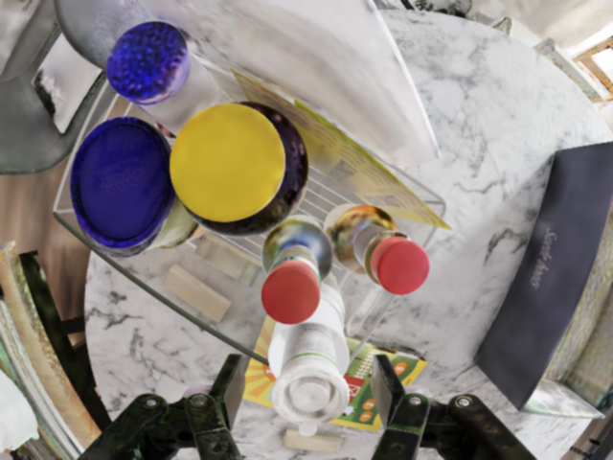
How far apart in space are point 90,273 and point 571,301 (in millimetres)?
548

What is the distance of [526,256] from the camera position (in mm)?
293

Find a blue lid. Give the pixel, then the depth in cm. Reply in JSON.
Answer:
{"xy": [121, 162], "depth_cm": 15.9}

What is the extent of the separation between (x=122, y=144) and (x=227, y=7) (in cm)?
12.4

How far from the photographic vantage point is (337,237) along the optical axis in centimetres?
18.8

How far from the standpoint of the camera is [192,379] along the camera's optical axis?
31.7cm

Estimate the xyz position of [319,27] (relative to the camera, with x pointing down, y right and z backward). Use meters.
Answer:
(-0.054, 0.003, -0.065)

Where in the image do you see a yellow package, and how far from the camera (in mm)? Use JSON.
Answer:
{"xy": [331, 154], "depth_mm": 180}

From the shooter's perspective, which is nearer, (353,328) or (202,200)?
(202,200)

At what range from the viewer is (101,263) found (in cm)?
30.2

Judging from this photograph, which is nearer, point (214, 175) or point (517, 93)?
point (214, 175)

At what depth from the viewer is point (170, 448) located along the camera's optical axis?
3.33 inches

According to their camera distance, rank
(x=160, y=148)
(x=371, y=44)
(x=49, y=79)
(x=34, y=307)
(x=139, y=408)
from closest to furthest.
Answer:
(x=371, y=44), (x=139, y=408), (x=160, y=148), (x=34, y=307), (x=49, y=79)

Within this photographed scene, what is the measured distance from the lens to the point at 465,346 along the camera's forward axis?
0.312 metres

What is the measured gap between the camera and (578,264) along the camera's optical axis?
20.3 cm

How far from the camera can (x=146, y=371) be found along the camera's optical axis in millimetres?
317

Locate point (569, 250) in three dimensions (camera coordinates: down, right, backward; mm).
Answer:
(22, 281, -222)

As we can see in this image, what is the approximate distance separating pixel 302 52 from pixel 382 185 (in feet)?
0.303
